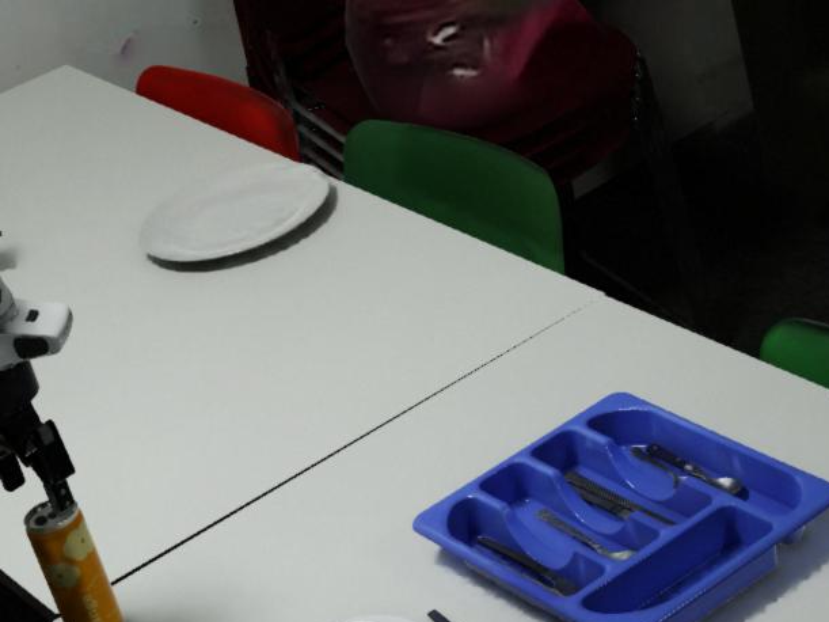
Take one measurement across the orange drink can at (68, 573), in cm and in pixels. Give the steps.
Actual size ≈ 5.7 cm
Edge pixels: (47, 582), (101, 560)
Size in the image = √((101 − 47)² + (582 − 560)²) = 58 px
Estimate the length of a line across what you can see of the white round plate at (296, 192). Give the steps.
Actual size ≈ 26.2 cm
Edge pixels: (138, 243), (328, 180)
Size in the image = √((328 − 138)² + (243 − 180)²) = 200 px
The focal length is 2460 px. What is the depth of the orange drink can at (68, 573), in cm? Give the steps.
Distance from the camera = focal length × actual size / size in the image = 2460 × 5.7 / 58 = 241.8 cm
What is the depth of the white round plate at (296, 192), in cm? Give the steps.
Distance from the camera = focal length × actual size / size in the image = 2460 × 26.2 / 200 = 322.3 cm
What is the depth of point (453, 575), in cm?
242.6
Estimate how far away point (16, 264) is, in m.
3.314
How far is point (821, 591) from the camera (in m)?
2.259
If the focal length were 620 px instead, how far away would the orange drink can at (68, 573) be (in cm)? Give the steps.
Distance from the camera = focal length × actual size / size in the image = 620 × 5.7 / 58 = 60.9 cm
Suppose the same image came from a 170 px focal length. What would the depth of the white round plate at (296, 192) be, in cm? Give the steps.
Distance from the camera = focal length × actual size / size in the image = 170 × 26.2 / 200 = 22.3 cm
